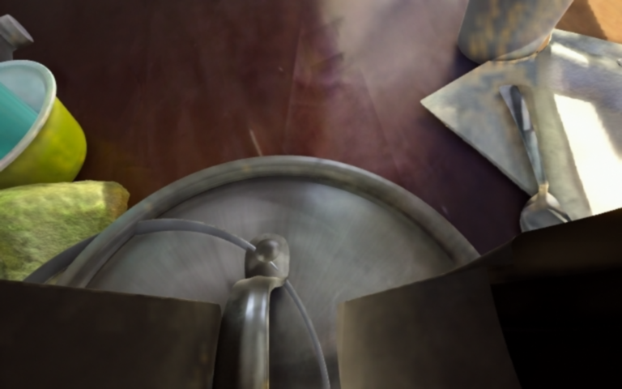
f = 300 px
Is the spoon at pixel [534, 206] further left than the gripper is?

no

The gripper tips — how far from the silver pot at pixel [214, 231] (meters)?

The fingertips are 0.064 m from the silver pot at pixel [214, 231].

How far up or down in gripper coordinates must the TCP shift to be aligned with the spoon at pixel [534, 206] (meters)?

The gripper's vertical error to the spoon at pixel [534, 206], expressed in its own frame, is 0.017 m down.

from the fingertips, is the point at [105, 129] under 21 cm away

no

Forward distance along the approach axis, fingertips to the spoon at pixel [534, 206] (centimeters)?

12.0 cm forward.

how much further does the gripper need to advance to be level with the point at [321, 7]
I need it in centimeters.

Around 31.7 cm forward.

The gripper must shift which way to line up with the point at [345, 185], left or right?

Confirmed: right.

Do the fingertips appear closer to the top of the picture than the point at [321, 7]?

No.

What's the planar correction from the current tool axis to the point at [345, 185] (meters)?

The sideways and vertical offset from the gripper's axis to the point at [345, 185] is 0.025 m right and 0.013 m up.

